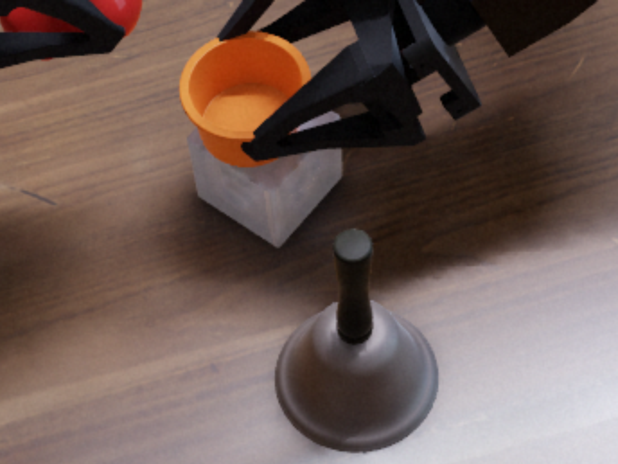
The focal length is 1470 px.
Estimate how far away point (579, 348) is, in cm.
69.7
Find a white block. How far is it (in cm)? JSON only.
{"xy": [281, 209], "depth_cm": 71.8}
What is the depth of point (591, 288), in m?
0.71
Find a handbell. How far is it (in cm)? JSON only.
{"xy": [358, 362], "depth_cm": 65.3}
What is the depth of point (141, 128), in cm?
77.8
